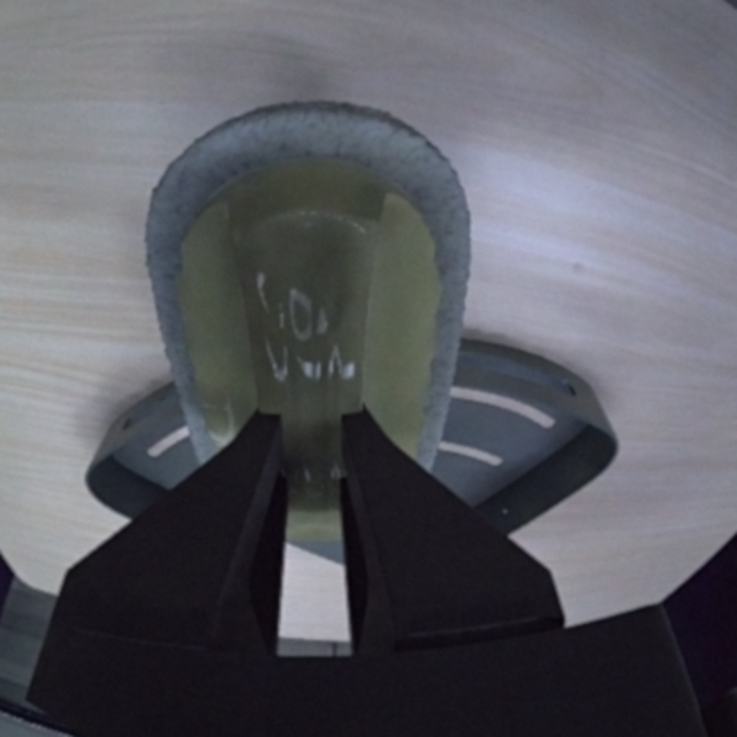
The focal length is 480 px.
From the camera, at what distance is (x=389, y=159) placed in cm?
9.3

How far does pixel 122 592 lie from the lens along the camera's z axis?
0.042m

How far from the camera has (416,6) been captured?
5.39 inches

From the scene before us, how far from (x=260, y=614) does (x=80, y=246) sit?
0.177 m

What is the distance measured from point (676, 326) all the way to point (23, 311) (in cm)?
35.6

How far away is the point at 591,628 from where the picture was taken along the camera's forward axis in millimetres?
42

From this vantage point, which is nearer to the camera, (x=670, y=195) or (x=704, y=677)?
(x=670, y=195)

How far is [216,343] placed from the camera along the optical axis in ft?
0.361

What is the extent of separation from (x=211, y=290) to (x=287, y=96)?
3.91 inches

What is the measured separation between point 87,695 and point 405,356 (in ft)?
0.319

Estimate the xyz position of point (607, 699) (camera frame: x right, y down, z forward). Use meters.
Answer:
(0.025, 0.033, 0.036)

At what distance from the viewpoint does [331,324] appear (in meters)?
0.087

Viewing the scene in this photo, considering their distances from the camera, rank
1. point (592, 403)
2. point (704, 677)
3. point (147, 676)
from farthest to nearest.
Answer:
point (704, 677) > point (592, 403) > point (147, 676)

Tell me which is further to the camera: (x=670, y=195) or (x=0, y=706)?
(x=0, y=706)

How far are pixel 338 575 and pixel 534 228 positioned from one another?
301 mm

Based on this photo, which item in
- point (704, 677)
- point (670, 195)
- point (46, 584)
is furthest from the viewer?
point (704, 677)

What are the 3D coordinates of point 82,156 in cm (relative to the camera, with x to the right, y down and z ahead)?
(-11.6, -8.6, 15.7)

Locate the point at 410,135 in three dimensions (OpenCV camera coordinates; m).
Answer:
(0.010, -0.048, 0.091)

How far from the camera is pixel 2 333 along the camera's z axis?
205mm

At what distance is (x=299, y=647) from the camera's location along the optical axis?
122.6cm

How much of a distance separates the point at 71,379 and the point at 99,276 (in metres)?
0.072

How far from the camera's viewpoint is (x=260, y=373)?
0.294ft

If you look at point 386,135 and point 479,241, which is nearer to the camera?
point 386,135
